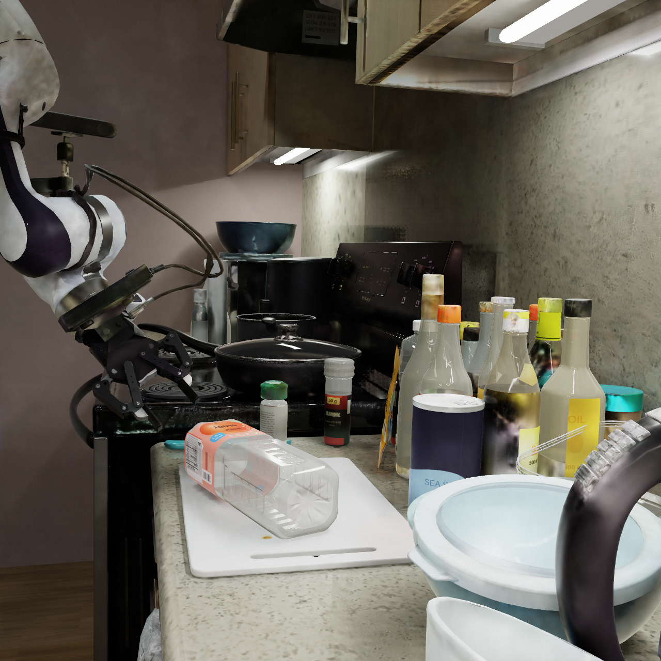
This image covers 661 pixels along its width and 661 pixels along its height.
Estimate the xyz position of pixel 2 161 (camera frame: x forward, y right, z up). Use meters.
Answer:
(0.952, -0.416, 0.214)

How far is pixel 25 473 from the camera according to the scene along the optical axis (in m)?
2.67

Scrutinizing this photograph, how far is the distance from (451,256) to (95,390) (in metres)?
0.63

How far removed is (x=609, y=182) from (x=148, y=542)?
893 millimetres

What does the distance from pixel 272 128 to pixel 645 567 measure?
63.97 inches

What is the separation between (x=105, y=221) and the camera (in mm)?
1021

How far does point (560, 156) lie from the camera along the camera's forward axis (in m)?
1.13

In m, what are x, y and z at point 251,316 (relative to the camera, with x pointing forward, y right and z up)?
(1.926, -0.202, 0.035)

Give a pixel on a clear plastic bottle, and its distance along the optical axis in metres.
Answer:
[277,473], 0.788 metres

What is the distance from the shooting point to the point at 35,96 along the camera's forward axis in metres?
1.01

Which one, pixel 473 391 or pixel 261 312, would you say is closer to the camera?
pixel 473 391

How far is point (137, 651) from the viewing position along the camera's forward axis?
1.24m

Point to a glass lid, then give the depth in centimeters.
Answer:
(275, 352), 129.6 centimeters

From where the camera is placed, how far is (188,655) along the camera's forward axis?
22.89 inches

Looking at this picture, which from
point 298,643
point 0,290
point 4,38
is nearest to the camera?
point 298,643

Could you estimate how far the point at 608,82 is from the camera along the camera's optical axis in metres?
1.02

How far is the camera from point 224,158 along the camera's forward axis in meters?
2.73

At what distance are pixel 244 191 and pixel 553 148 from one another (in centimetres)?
175.5

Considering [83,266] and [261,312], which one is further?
[261,312]
